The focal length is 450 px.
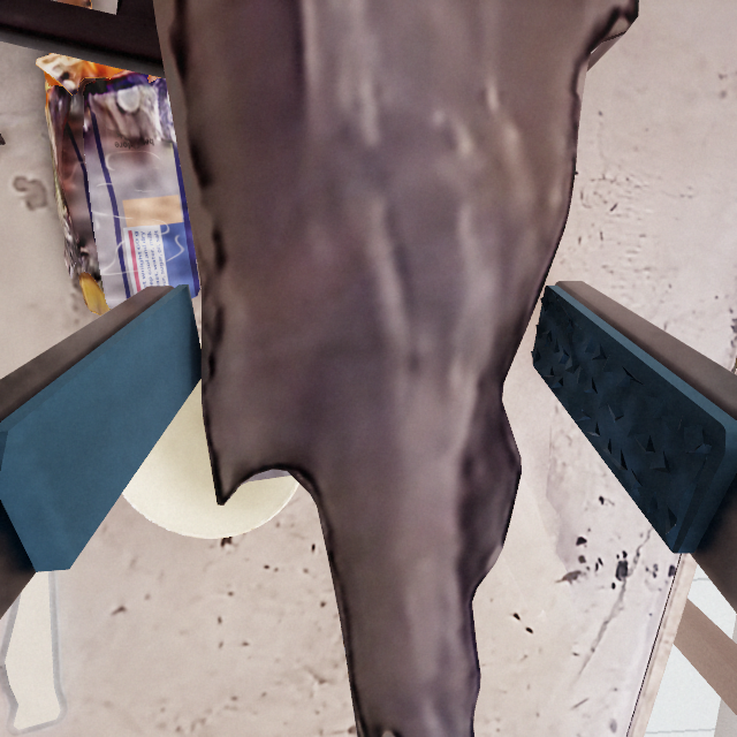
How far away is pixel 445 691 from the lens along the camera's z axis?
0.308 ft

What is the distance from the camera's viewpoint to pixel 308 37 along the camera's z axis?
0.075 meters

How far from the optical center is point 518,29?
77mm

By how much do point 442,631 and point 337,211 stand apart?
0.084 metres

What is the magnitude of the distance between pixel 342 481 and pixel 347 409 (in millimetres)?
15

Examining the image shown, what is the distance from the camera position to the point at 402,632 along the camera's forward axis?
92 mm

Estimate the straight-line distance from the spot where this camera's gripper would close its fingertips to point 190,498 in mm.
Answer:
156

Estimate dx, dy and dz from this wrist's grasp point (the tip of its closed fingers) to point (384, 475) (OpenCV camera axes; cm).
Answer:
(0.3, 2.9, -1.1)

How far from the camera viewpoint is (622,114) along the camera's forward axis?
0.883 feet

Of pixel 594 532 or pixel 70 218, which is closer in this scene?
pixel 70 218

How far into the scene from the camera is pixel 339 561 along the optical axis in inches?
3.61

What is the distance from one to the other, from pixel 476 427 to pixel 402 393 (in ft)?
0.048

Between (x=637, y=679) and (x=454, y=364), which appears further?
(x=637, y=679)

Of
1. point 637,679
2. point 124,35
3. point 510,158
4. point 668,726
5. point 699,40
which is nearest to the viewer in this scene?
point 510,158

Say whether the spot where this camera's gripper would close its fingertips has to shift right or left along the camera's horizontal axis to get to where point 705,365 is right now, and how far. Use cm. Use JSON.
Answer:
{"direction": "right", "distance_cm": 4.3}

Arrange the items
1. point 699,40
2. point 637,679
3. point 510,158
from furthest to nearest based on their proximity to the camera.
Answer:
point 637,679 > point 699,40 > point 510,158

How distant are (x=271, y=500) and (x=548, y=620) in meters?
0.241

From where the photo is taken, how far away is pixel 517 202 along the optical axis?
0.243 feet

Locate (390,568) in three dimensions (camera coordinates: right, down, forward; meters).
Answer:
(0.004, 0.039, 0.089)

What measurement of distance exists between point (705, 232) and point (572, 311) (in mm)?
274

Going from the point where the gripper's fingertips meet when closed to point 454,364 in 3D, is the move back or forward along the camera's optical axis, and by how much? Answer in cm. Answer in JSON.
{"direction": "back", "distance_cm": 1.8}

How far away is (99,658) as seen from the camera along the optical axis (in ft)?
1.064

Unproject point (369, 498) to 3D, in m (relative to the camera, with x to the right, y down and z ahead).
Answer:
(0.000, 0.025, 0.087)

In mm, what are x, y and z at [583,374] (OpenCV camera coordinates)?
(36, 1, 76)

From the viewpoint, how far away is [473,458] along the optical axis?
0.270 ft

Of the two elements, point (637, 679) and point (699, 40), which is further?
point (637, 679)

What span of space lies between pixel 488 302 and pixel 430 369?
15 mm
